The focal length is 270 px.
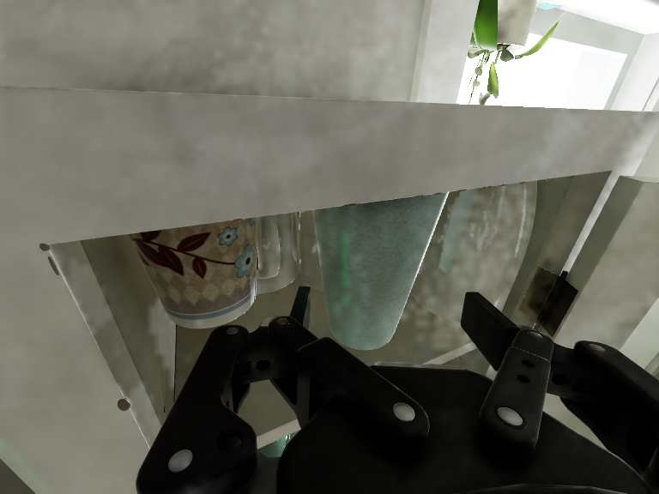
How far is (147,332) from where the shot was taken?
0.644ft

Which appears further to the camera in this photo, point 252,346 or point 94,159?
point 252,346

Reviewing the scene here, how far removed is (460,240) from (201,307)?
0.211 m

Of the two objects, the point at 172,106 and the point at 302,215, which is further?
the point at 302,215

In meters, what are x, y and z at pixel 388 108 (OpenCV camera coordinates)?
(0.021, -0.050, 0.099)

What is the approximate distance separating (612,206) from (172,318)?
32.4cm

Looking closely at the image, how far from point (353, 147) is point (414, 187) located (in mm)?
37

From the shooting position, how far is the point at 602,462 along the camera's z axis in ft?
0.207

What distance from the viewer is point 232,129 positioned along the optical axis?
81mm

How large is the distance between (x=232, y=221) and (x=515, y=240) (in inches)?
8.68

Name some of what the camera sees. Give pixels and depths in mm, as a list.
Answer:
- potted orchid (508, 27): 456 mm

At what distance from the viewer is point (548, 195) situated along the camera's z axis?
248 millimetres

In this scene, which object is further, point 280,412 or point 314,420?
point 280,412

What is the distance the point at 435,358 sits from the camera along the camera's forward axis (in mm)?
286

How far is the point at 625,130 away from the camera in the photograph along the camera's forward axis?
0.579 ft

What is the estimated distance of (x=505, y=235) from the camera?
22.1 cm

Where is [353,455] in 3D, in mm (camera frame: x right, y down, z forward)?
(5, 48, 62)

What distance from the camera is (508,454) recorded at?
0.206 ft
